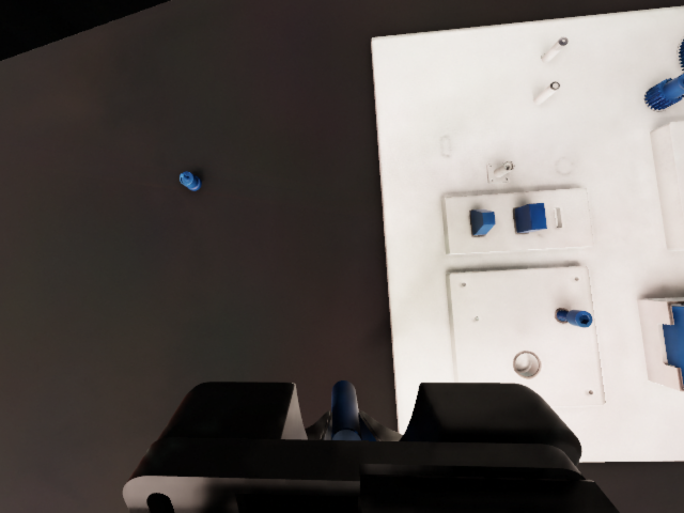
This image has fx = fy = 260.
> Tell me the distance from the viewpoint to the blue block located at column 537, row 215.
approx. 21.8 centimeters
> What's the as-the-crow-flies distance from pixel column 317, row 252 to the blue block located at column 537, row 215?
approx. 17.7 centimeters
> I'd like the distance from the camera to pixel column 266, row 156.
approx. 24.9 centimeters
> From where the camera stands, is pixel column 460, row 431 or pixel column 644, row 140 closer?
pixel column 460, row 431
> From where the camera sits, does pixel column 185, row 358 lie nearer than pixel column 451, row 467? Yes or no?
no
